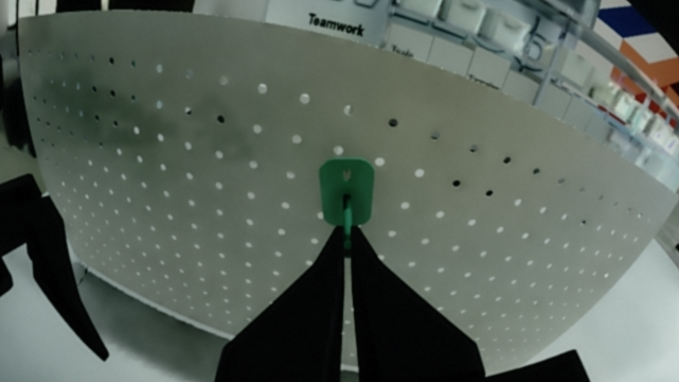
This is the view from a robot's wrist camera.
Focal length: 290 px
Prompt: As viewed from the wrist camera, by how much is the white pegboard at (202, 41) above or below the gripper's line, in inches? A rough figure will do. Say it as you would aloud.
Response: up by three inches

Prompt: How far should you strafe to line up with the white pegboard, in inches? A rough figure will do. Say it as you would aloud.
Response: left by three inches

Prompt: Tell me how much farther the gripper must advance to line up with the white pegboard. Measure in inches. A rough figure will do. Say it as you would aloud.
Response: three inches

